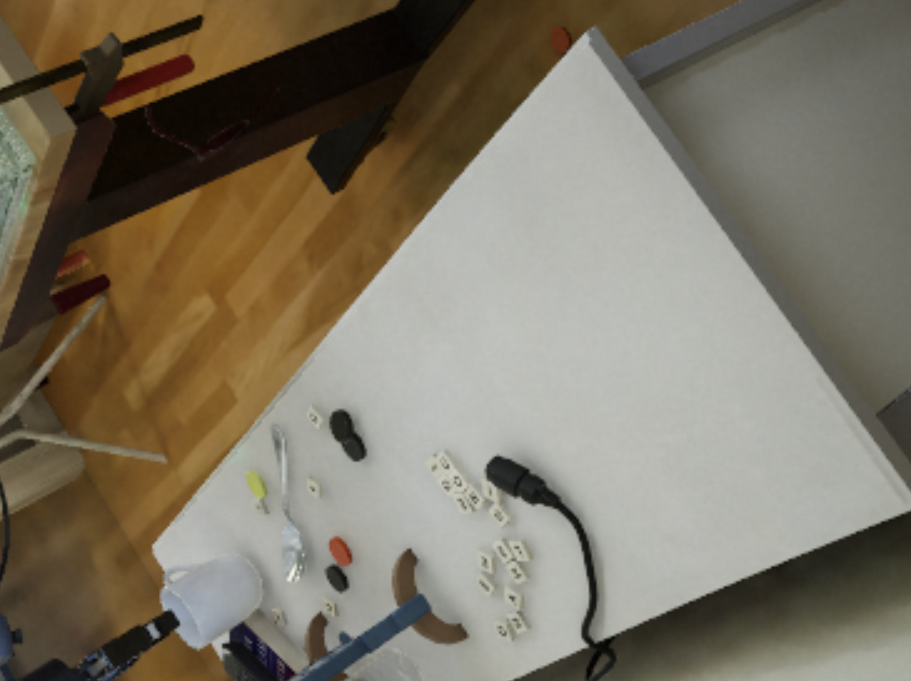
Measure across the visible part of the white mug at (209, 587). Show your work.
Physical size ≈ 8.5 cm
Endpoints: (196, 564), (231, 628)
Size in pixels = √((231 - 196)² + (628 - 564)²) = 73 px
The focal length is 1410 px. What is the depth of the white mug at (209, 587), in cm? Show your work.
Depth = focal length × physical size / size in pixels = 1410 × 8.5 / 73 = 164.2 cm
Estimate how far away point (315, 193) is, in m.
2.398
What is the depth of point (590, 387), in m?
1.042
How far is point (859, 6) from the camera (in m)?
1.074
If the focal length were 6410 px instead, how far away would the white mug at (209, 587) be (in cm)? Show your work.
Depth = focal length × physical size / size in pixels = 6410 × 8.5 / 73 = 746.4 cm
